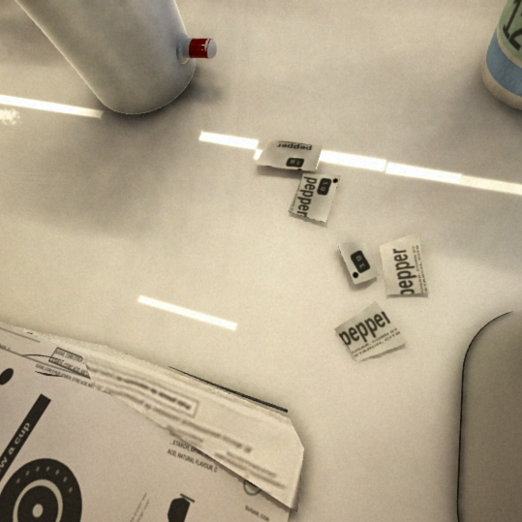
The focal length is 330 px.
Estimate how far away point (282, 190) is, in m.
0.197
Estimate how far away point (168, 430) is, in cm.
16.0
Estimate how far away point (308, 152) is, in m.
0.198
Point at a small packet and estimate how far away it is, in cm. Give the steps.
Location: (308, 204)
Opposite edges: (297, 188), (332, 199)
Apparent size = √((332 − 297)² + (199 − 188)²) = 37 px
Physical size ≈ 2.2 cm
Depth = focal length × physical size ÷ apparent size = 330 × 2.2 ÷ 37 = 19.6 cm
